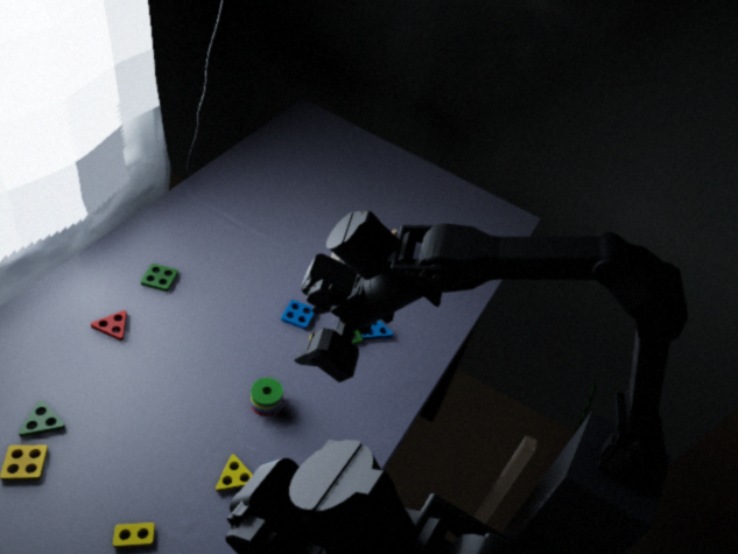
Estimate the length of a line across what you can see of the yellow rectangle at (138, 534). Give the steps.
Real size ≈ 4.6 cm
Opposite edges: (113, 536), (153, 534)
Size in the image = √((153 - 113)² + (536 - 534)²) = 40 px
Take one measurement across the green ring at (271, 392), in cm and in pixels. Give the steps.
Real size ≈ 5.4 cm
Opposite edges: (266, 377), (266, 416)
Size in the image = 416 - 377 = 39 px
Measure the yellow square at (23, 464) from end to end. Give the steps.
Real size ≈ 4.6 cm
Opposite edges: (23, 445), (23, 480)
Size in the image = 480 - 445 = 35 px
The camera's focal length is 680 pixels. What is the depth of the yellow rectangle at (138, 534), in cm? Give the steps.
Depth = focal length × real size / size in the image = 680 × 4.6 / 40 = 78.2 cm
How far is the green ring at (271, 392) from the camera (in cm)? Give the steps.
Depth = focal length × real size / size in the image = 680 × 5.4 / 39 = 94.2 cm
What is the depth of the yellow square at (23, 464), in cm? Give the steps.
Depth = focal length × real size / size in the image = 680 × 4.6 / 35 = 89.4 cm
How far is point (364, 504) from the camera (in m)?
0.409
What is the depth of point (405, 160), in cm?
145.3
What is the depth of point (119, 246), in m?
1.120
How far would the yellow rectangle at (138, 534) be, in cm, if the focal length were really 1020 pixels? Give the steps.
Depth = focal length × real size / size in the image = 1020 × 4.6 / 40 = 117.3 cm
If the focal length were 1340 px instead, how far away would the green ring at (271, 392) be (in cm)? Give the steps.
Depth = focal length × real size / size in the image = 1340 × 5.4 / 39 = 185.5 cm
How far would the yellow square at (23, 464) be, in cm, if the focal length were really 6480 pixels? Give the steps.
Depth = focal length × real size / size in the image = 6480 × 4.6 / 35 = 851.7 cm
